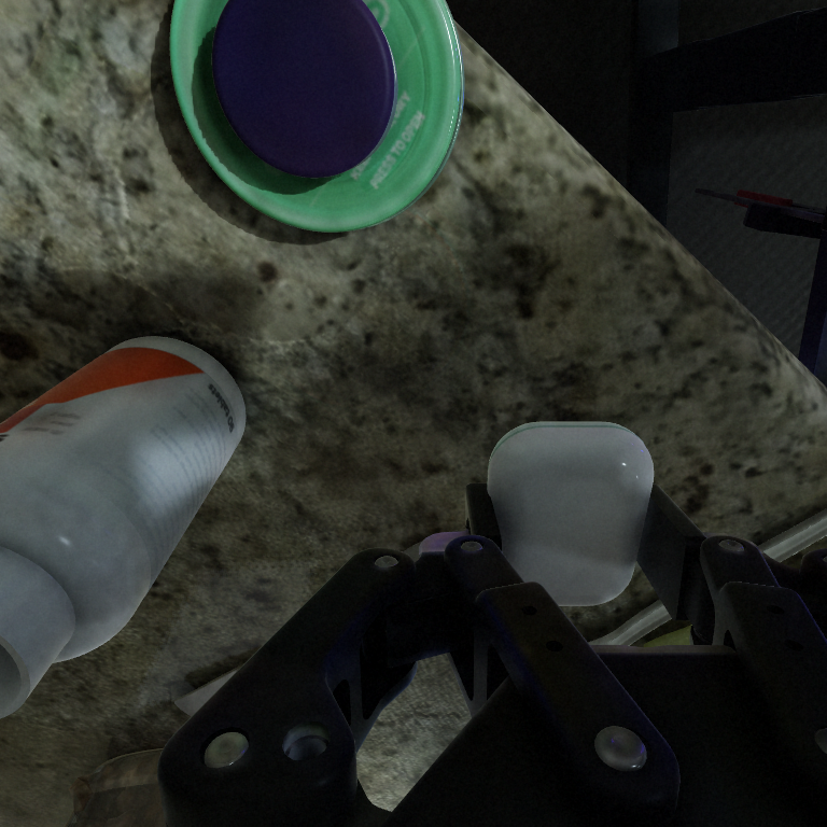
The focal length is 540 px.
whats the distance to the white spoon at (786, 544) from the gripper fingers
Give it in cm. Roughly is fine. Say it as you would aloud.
twelve centimetres
